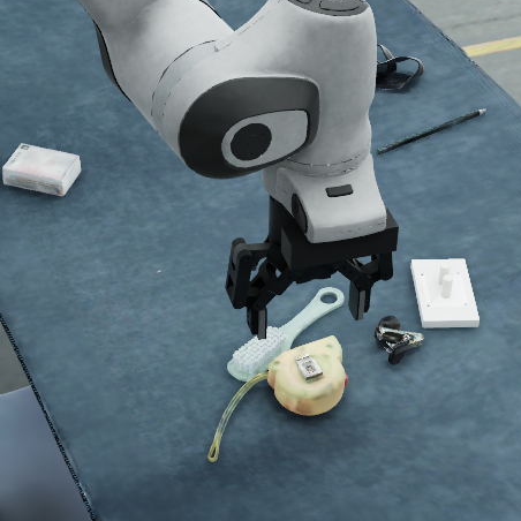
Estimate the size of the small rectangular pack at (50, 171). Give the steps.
Real span ≈ 7.9 cm
Edges: (6, 162), (77, 177)
Span in pixels = √((77 − 6)² + (177 − 162)²) = 73 px
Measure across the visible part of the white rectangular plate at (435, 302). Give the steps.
Real span ≈ 6.2 cm
Edges: (417, 298), (471, 288)
Span in pixels = √((471 − 417)² + (298 − 288)²) = 55 px
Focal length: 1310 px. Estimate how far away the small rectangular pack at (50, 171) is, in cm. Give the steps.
Distance from the camera = focal length × real span ÷ span in pixels = 1310 × 7.9 ÷ 73 = 141.8 cm
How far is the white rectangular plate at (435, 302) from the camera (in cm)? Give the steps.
Distance from the camera = focal length × real span ÷ span in pixels = 1310 × 6.2 ÷ 55 = 147.7 cm
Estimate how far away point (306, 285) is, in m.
1.401
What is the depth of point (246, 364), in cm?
127.8
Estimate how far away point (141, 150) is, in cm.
156.7
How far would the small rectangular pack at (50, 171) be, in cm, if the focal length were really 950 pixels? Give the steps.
Distance from the camera = focal length × real span ÷ span in pixels = 950 × 7.9 ÷ 73 = 102.8 cm
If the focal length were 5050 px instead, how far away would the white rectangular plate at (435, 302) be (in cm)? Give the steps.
Distance from the camera = focal length × real span ÷ span in pixels = 5050 × 6.2 ÷ 55 = 569.3 cm
